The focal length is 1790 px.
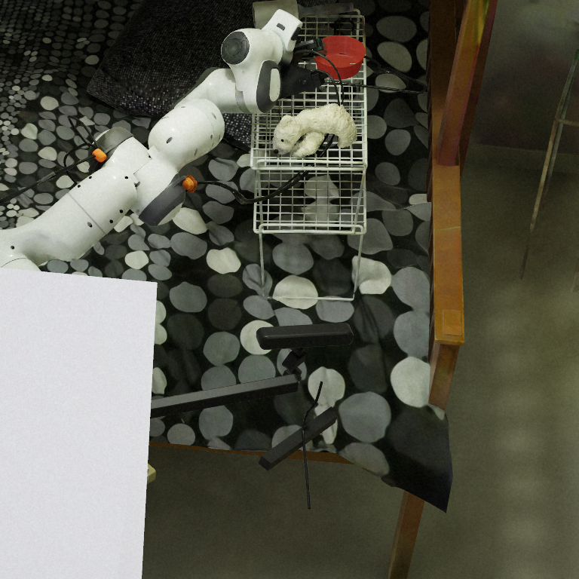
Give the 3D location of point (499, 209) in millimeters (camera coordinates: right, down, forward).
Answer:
(644, -246, 5476)

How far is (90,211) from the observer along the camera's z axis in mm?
3404

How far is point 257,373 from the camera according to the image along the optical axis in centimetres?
397.3

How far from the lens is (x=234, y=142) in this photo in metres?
4.356

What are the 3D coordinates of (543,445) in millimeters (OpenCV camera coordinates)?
(687, 420, 4822)

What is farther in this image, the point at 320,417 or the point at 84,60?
the point at 84,60

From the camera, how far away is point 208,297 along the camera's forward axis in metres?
4.013

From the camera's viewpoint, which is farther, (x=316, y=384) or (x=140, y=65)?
(x=140, y=65)

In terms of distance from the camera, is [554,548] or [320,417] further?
[554,548]

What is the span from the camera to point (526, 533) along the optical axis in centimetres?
460.6

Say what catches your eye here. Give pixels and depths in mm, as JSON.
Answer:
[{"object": "white plush toy", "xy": [326, 120], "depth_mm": 3814}, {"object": "black clothes hanger", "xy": [421, 88], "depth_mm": 4000}, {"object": "white wire shelf rack", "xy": [361, 234], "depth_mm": 3953}]

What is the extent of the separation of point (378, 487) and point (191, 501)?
19.39 inches

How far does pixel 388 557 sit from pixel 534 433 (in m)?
0.606

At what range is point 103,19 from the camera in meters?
4.701

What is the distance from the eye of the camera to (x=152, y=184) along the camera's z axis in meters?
3.496

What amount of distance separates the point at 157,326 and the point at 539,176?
1.995m

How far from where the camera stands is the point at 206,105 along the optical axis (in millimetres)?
3584

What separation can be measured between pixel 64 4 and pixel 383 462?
157.4cm
